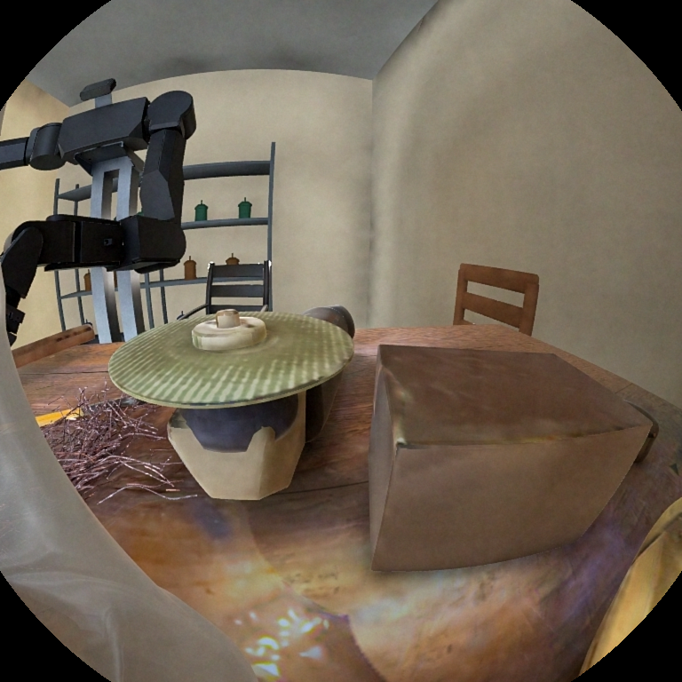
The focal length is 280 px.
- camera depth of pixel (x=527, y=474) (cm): 7.0
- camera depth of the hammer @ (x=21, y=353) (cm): 19.4
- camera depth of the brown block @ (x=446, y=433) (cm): 7.4
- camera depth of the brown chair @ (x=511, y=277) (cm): 69.8
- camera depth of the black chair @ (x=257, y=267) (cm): 142.6
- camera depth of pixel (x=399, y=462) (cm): 7.2
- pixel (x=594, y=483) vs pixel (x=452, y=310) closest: pixel (x=594, y=483)
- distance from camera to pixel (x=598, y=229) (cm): 61.3
